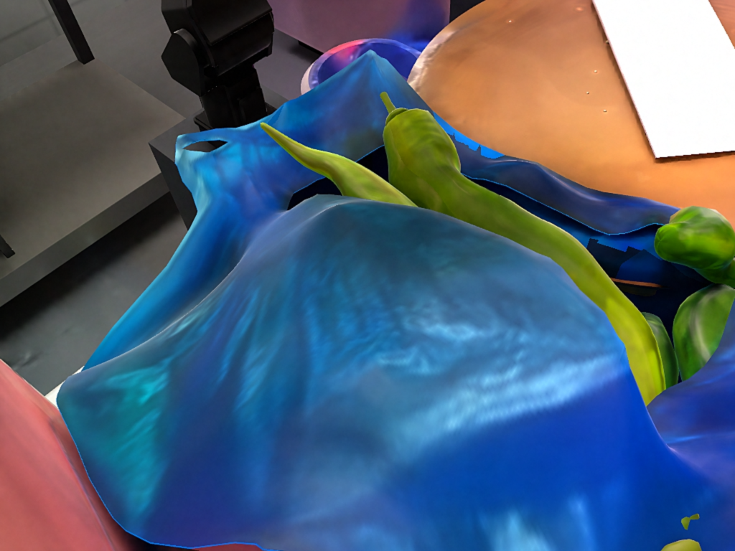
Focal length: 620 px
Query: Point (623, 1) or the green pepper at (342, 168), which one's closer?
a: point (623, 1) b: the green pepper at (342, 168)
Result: b
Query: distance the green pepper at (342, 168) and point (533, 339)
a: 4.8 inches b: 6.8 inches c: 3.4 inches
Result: b
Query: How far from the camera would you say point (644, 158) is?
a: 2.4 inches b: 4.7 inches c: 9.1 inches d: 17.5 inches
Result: d
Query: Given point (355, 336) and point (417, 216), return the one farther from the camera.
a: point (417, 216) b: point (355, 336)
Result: a
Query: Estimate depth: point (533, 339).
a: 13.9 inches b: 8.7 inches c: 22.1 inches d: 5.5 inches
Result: b
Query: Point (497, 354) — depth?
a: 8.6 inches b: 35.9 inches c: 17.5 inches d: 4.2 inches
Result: a
